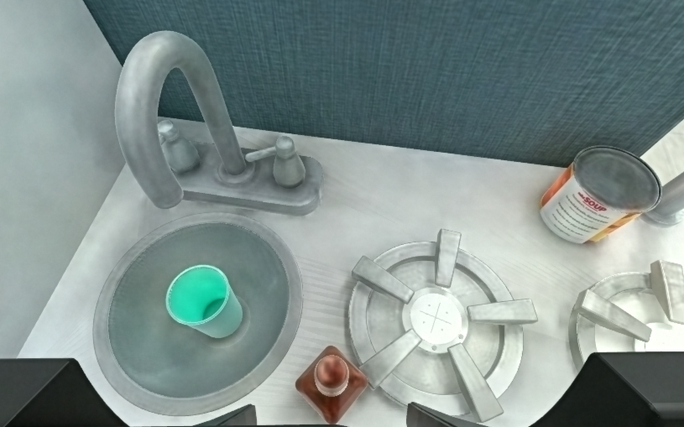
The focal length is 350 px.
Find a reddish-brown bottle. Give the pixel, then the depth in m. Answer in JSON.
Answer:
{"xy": [335, 380], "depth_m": 0.155}

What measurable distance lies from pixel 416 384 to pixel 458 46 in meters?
0.244

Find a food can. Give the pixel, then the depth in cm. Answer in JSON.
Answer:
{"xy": [598, 172], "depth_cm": 28.1}

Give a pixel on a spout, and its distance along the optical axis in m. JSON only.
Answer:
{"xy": [142, 164], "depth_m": 0.179}

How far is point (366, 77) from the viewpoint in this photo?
29.7 cm

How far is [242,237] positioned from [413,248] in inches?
5.97

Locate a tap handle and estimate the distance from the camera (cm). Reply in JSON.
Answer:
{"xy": [285, 152], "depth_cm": 28.0}

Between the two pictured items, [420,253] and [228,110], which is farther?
[228,110]

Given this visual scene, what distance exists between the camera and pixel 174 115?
37.1 cm

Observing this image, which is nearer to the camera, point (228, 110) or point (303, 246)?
point (303, 246)

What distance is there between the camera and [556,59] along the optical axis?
261mm

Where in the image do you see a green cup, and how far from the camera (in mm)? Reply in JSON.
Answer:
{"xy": [201, 285], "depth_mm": 303}

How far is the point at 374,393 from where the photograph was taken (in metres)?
0.245

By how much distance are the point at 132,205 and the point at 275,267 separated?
5.59 inches

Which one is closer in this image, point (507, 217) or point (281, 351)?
point (281, 351)

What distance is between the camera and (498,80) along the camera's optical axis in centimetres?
28.2

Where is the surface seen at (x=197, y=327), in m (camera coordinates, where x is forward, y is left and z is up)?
(0.269, 0.113, -0.089)

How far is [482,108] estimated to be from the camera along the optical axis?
0.307m

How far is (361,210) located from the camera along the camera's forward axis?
320 mm

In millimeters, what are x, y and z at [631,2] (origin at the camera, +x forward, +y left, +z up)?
(224, -175, 127)

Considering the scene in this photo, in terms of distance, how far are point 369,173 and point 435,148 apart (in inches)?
2.85

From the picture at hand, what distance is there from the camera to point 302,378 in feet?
0.675
